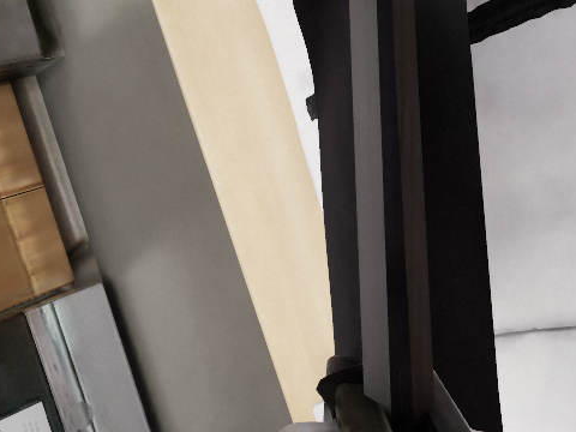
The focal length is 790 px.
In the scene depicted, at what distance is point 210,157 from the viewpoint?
475mm

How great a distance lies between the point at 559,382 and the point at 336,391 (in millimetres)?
211

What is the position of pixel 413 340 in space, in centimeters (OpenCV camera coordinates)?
(2.2, 2.1, 13.7)

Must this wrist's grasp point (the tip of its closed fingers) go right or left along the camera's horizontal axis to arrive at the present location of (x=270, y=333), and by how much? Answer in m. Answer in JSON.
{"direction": "left", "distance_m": 0.029}

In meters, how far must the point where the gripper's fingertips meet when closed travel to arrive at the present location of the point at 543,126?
0.168

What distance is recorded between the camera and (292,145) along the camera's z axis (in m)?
0.424

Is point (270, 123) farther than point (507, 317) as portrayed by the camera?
Yes

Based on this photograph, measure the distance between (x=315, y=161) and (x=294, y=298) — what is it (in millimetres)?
102

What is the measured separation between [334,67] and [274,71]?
24.8 centimetres

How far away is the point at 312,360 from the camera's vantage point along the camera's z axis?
1.527ft

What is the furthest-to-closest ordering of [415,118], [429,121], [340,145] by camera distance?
[429,121] → [340,145] → [415,118]

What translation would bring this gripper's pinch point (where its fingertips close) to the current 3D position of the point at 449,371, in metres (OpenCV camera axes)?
(0.025, 0.003, 0.046)

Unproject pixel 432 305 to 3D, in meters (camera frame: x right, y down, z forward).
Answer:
(0.038, 0.023, 0.209)

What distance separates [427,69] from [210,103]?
26.3cm

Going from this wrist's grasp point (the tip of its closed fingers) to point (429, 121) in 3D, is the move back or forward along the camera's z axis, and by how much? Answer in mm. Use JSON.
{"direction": "forward", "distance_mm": 45}

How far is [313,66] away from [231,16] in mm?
250

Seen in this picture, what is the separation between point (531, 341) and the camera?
0.331 metres

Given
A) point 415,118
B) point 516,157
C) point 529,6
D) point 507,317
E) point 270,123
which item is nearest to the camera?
point 415,118

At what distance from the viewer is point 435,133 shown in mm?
213

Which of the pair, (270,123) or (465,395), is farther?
(270,123)

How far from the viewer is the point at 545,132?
0.297 meters

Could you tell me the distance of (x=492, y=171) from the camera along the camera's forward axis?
0.318 m

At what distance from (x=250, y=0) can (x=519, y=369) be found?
22.6 cm

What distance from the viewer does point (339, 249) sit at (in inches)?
6.90

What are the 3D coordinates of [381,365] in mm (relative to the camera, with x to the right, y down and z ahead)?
(16, 26, 139)

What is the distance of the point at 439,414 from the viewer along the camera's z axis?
0.139 metres

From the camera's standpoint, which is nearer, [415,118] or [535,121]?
[415,118]
